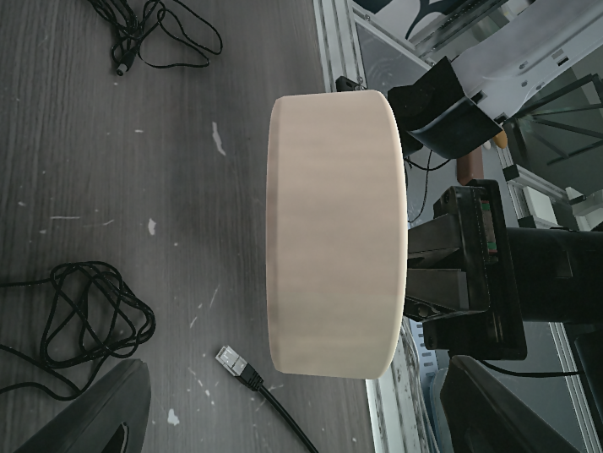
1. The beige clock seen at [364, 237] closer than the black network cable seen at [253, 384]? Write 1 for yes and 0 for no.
1
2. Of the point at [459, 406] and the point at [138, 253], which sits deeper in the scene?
The point at [138, 253].
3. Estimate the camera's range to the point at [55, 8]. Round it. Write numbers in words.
Twelve inches.
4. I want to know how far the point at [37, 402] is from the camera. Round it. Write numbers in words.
Eight inches.
